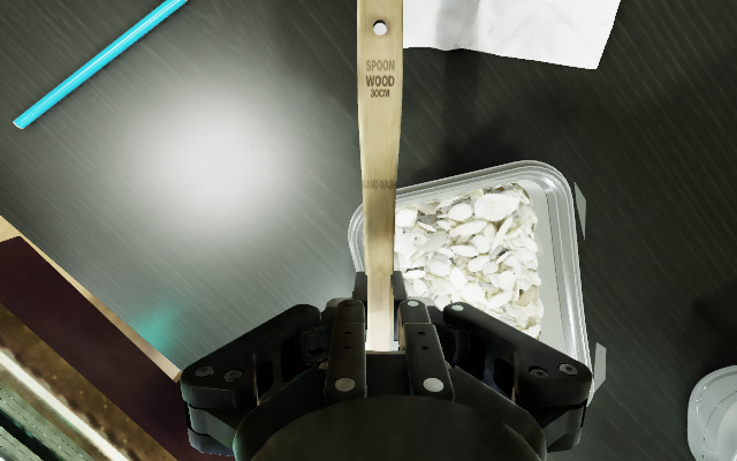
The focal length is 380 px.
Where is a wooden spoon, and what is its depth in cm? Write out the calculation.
Pixel: (381, 198)
Endpoints: (361, 175), (397, 175)
Size in the image = 397 - 361 = 36 px
Actual size ≈ 1.7 cm
Distance = focal length * actual size / size in the image = 380 * 1.7 / 36 = 17.9 cm
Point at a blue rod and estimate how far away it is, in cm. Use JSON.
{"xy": [82, 73], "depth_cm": 27.0}
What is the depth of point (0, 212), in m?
0.313
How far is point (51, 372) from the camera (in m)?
0.308
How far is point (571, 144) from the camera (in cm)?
27.7
